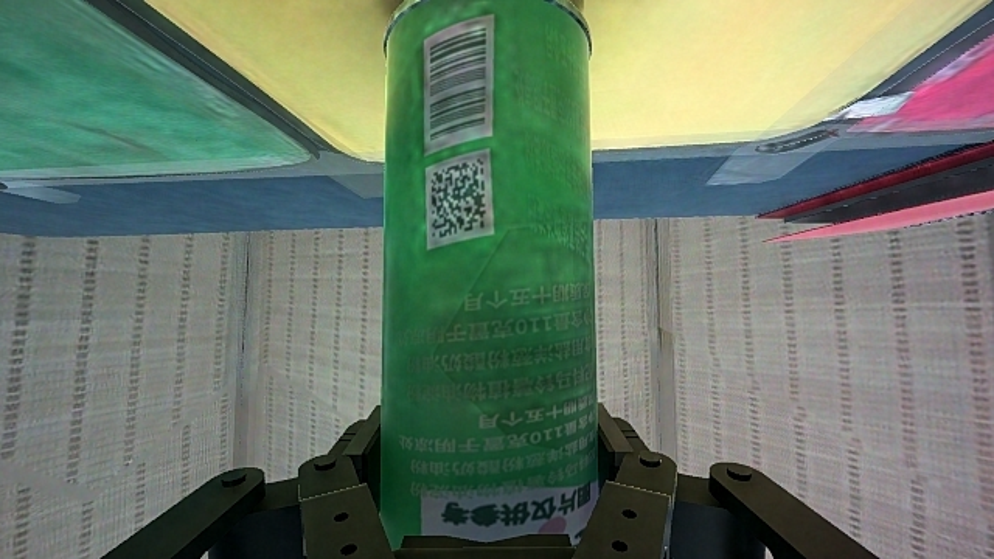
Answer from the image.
Query: sideways and vertical correction to aim the gripper at the mat at (952, 41)? Measure in inches.
Result: 6.7 to the right / 5.4 up
Query: Relative to my fingertips, how far to the side is the red spiral notebook at (974, 171)? Measure in inches.
Result: 13.1 to the right
Query: Relative to the claw's center line in the wrist camera, how far up or down is the red spiral notebook at (974, 171)? Measure in inches.
Result: 4.4 up
Query: How far must the jaws travel forward to reach the level of the red spiral notebook at (974, 171)? Measure in inches. Number only.
Result: 6.3
Query: How far forward, along the gripper's axis, is the mat at (952, 41) from the tips of the jaws? Measure in inches. Number only.
Result: 1.0
